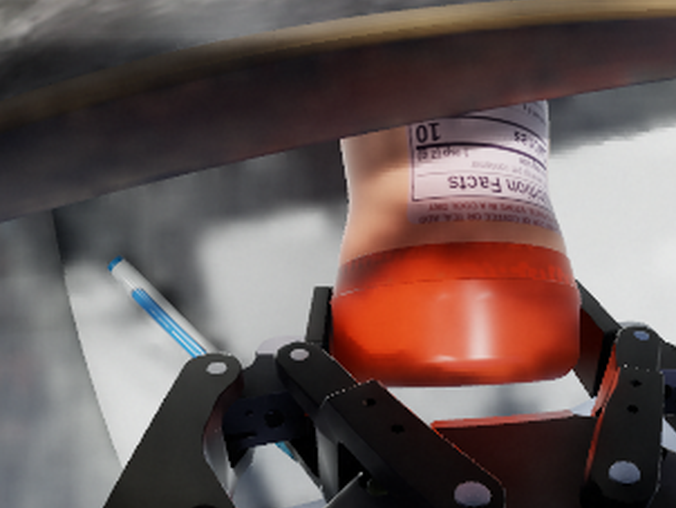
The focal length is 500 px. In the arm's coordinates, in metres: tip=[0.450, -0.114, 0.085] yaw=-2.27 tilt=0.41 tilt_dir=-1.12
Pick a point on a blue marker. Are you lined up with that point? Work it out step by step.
Blue marker: pixel (155, 305)
Going straight down, the gripper lands at: (428, 297)
Offset right in the picture ≈ -0.106 m
Offset up in the picture ≈ -0.006 m
Picture right, in the arm's axes = (cos(yaw), sin(yaw)) = (cos(-2.27), sin(-2.27)) = (-0.644, -0.765)
Picture up, in the arm's axes = (-sin(yaw), cos(yaw)) = (0.765, -0.644)
Move = offset right × picture right + offset up × picture up = -0.106 × (-0.644, -0.765) + (-0.006) × (0.765, -0.644) = (0.064, 0.085) m
Target = tip + move = (0.450, -0.114) + (0.064, 0.085) = (0.514, -0.029) m
Length of the move = √(0.064² + 0.085²) = 0.106 m
Lined up (within 0.02 m)? 0.106 ≥ 0.02, so no
